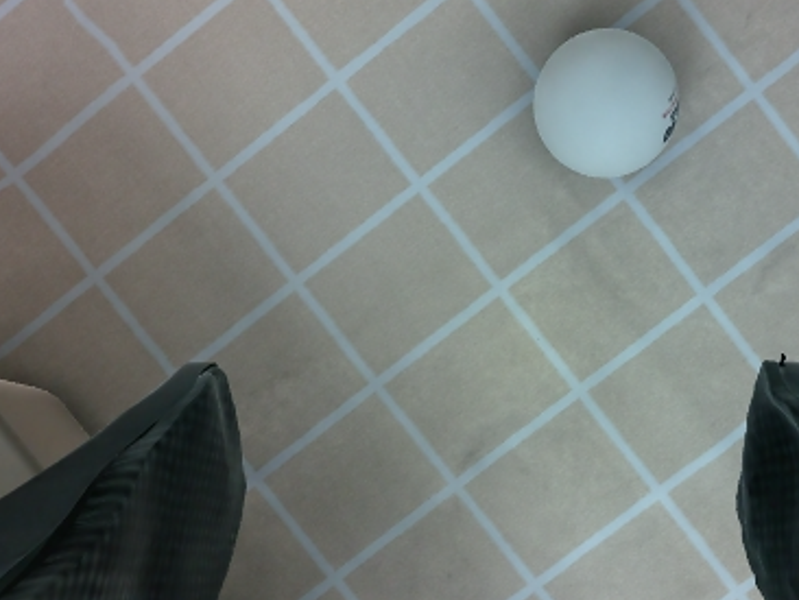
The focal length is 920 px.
Compared with the jaws, is the white table tennis ball at (x=586, y=105) on the left or the right?
=> Right.
Compared with the jaws, is the spot at pixel (x=180, y=151) on the left or the right?
=> Left.
How far forward along the gripper's axis does the white table tennis ball at (x=586, y=105) sit relative to the gripper's fingertips? Answer in centimeters. Round it.
=> ~14 cm.
fingertips to the spot at pixel (x=180, y=151), forward component along the tool axis only? Answer in centimeters. Round it.
=> ~17 cm.
